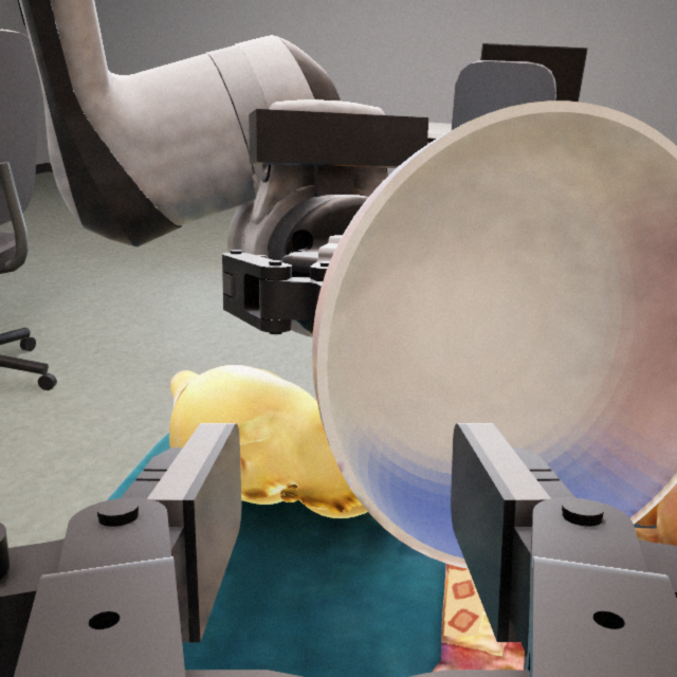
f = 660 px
How much distance separates the camera from the point at (367, 310)? (in millimeters) Answer in JSON.
=> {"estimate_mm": 194}
In this image, is the point at (209, 165) over 670 millimeters away from the camera? Answer in JSON.
=> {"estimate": false}
Quick sanity check: the point at (213, 430) more than 50 millimeters out from the camera? Answer in JSON.
=> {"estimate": true}
need distance the point at (213, 430) to the point at (550, 285)
(in millimeters) Answer in JSON.
=> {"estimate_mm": 133}
